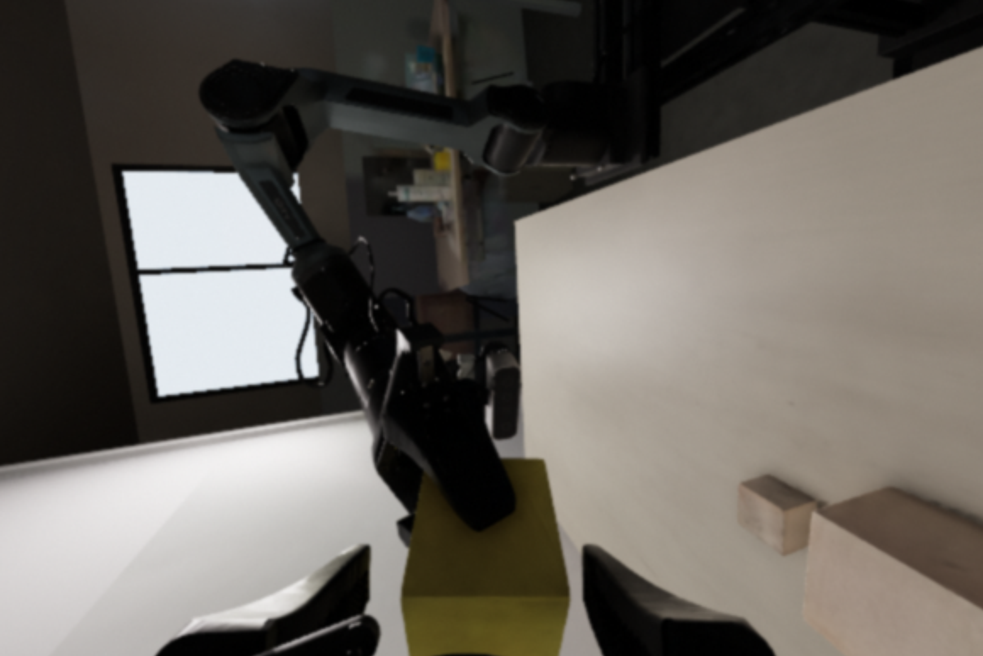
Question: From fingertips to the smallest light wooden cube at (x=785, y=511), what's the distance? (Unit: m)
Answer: About 0.289 m.

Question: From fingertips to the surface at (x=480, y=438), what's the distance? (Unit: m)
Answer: About 0.054 m.

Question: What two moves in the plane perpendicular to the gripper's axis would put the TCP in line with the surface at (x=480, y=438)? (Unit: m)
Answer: 0.002 m to the right; 0.047 m up.

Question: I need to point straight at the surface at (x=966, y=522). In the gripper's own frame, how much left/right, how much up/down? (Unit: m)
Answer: 0.295 m to the right; 0.013 m down.

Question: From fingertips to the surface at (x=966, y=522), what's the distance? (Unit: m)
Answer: About 0.303 m.

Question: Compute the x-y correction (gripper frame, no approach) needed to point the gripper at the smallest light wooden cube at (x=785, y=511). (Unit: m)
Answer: 0.247 m to the right; 0.038 m down.

